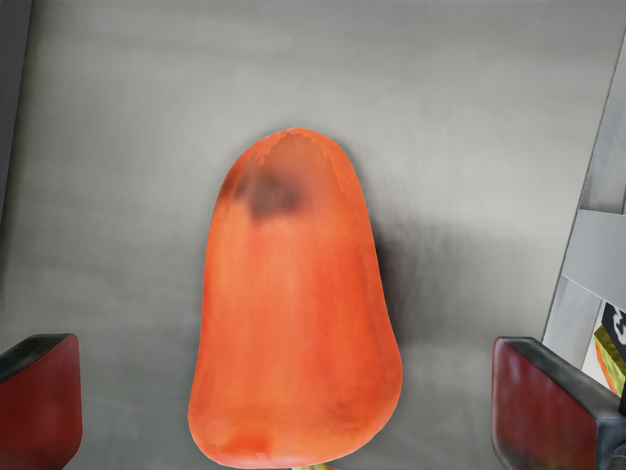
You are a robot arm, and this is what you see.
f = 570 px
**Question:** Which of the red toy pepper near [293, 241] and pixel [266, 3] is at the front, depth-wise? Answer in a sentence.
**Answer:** The red toy pepper near [293, 241] is the nearer one.

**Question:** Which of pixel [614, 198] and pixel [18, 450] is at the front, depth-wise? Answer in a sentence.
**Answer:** Pixel [18, 450] is the nearer one.

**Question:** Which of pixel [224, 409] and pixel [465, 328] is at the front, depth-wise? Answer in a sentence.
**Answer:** Pixel [224, 409] is the nearer one.

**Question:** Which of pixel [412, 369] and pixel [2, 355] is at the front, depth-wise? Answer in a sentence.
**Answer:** Pixel [2, 355] is the nearer one.

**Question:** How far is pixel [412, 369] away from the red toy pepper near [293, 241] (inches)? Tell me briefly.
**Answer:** Approximately 2.4 inches.

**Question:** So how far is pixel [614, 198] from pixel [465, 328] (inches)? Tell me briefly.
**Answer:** Around 28.1 inches.

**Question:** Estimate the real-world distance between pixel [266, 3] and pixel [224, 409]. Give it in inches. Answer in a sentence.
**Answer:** It's about 4.3 inches.

